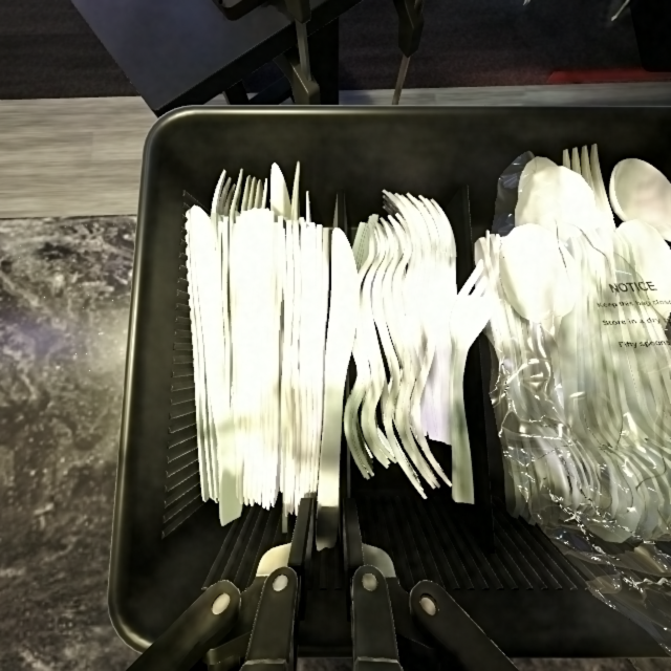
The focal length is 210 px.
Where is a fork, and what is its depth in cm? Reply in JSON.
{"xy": [471, 324], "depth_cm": 12.2}
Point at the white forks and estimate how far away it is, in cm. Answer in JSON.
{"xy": [425, 283], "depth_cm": 12.7}
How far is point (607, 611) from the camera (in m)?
0.09
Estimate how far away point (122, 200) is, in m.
1.01
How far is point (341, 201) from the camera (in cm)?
13.9
